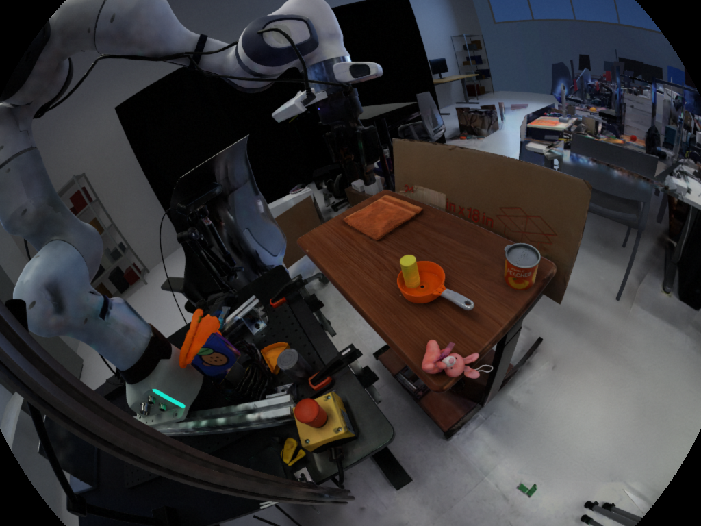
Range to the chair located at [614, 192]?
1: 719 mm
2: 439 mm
1
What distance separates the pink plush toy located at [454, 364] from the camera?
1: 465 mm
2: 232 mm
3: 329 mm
3
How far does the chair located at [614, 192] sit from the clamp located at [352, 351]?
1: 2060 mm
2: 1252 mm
2
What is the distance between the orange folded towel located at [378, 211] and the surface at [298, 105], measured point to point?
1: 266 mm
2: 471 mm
2
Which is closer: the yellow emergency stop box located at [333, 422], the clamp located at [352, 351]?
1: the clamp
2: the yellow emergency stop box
2
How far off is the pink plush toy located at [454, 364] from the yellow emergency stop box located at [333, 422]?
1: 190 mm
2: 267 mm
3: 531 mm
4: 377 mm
1
